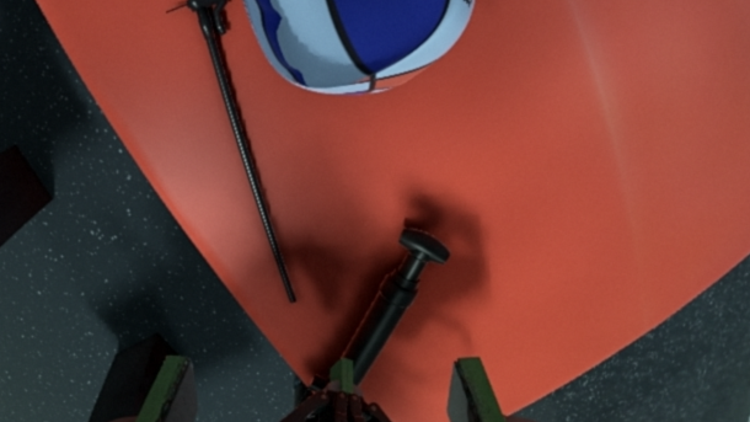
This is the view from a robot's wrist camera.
How far must I push the gripper forward so the fingertips line up with the black hand pump at 389,316?

about 25.1 centimeters

How far ahead along the tool axis is the long thin black rod at 194,3 from the TCP?

about 23.1 centimeters

If you want to line up with point 188,52, is it a left or a right move?

left

